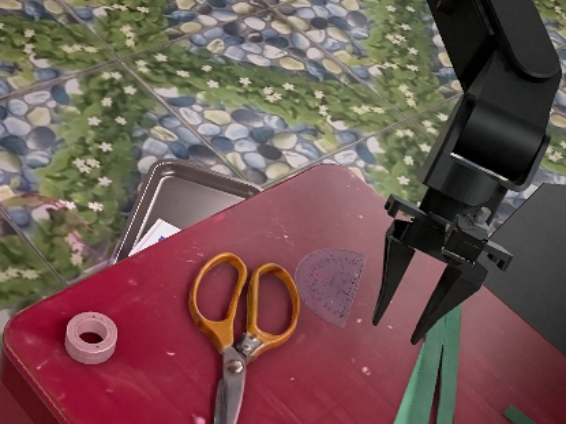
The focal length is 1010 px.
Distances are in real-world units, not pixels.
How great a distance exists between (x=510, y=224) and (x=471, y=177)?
681 mm

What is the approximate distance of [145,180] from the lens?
5.455ft

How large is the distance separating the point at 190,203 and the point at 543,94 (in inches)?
36.92

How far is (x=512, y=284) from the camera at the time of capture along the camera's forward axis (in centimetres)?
136.1

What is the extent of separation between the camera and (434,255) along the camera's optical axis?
0.799 metres

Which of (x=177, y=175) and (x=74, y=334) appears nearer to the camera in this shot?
(x=74, y=334)

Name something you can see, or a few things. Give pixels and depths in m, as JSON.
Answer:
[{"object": "tape roll", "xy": [90, 349], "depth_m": 0.806}, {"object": "purple half round protractor", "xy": [322, 291], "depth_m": 0.934}, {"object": "orange handled scissors", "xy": [227, 385], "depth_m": 0.825}]

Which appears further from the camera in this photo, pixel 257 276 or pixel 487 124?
pixel 257 276

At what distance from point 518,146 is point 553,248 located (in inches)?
26.57

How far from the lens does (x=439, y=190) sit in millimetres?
798

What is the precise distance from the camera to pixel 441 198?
0.806 metres

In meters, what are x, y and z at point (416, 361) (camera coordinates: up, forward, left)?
(-0.132, 0.902, -0.118)

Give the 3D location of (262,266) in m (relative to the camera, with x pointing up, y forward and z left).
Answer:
(-0.050, 0.924, 0.019)

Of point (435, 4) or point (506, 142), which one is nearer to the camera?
point (506, 142)

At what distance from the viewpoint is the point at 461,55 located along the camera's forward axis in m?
0.870

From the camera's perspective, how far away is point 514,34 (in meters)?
0.825

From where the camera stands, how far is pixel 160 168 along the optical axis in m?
1.701

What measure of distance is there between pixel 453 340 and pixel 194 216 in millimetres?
797
